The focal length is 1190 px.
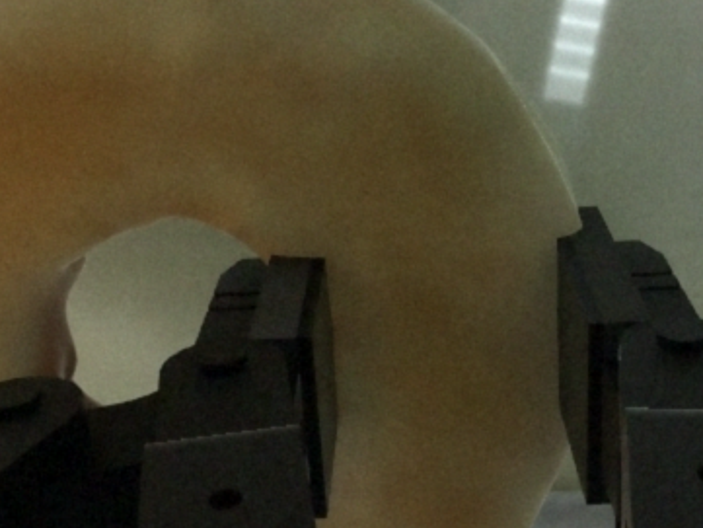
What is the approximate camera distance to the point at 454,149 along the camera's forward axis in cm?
13.5

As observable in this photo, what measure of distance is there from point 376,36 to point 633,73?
117 mm

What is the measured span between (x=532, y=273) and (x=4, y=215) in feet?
0.201

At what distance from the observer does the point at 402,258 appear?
13.9cm

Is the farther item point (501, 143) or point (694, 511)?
point (501, 143)

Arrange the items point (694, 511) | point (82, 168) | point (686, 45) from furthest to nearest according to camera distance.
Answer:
point (686, 45)
point (82, 168)
point (694, 511)

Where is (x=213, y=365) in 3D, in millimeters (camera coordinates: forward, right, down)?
(112, -13, 9)

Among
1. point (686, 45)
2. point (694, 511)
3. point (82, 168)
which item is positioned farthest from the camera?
point (686, 45)

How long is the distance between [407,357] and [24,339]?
4.6 centimetres

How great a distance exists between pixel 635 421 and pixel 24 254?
0.078 meters

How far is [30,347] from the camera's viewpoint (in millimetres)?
146

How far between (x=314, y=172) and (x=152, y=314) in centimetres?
13.0

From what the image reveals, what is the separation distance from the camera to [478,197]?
13.8cm

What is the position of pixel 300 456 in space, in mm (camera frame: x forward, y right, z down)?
(89, -4, 14)

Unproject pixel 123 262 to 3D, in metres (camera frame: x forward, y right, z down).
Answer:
(0.255, -0.048, 0.000)

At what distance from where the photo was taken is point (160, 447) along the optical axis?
9.2 cm

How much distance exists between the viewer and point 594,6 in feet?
0.759

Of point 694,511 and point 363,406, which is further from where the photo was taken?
point 363,406

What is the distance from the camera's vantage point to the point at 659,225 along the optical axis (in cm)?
24.5

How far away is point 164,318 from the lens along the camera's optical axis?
0.848 feet

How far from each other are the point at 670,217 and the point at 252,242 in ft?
0.422

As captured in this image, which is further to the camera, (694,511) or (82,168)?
(82,168)

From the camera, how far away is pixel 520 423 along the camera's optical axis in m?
0.147
